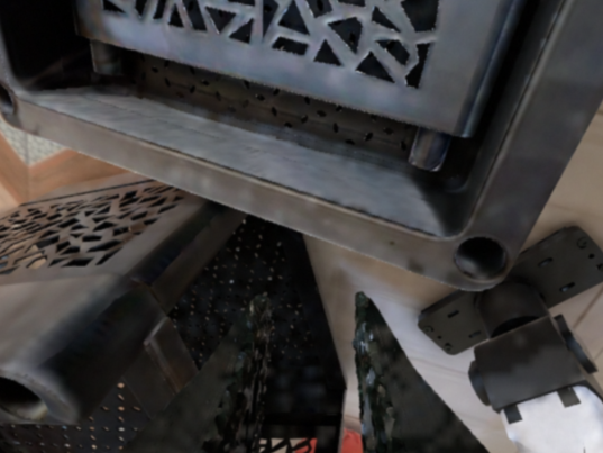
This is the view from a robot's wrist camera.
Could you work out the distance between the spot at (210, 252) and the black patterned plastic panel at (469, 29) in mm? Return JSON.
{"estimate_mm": 177}
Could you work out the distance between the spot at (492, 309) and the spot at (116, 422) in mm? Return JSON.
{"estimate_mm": 339}
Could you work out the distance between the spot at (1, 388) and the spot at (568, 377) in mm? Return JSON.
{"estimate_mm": 307}
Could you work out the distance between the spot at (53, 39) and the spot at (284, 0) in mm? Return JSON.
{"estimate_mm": 187}
